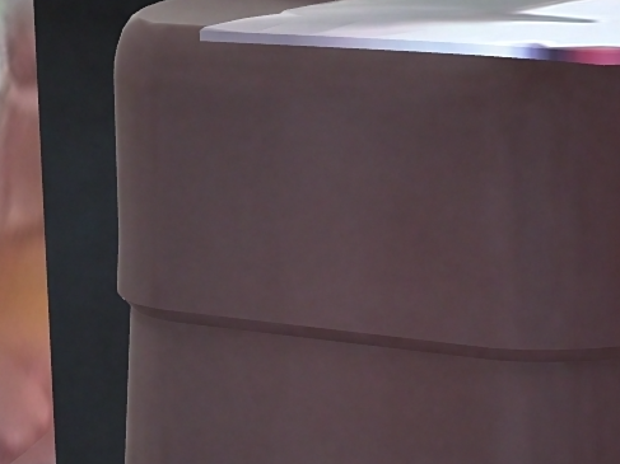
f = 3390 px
I need to know if the surface at x=301, y=463 is closer than 150 cm to the camera.
yes

depth from camera for the surface at x=237, y=365
Reply in plain English.
About 61.4 cm from the camera.

Work out how far the surface at x=35, y=460 is from the camera's viewpoint. Reply in plain English.
I'd say 137.7 cm.

How far from the surface at x=509, y=315 is the surface at x=301, y=463? Reply in plain English.
~5.5 cm

What's the camera depth reading for the surface at x=336, y=176? Reply in plain English.
The surface at x=336, y=176 sits about 59.3 cm away.

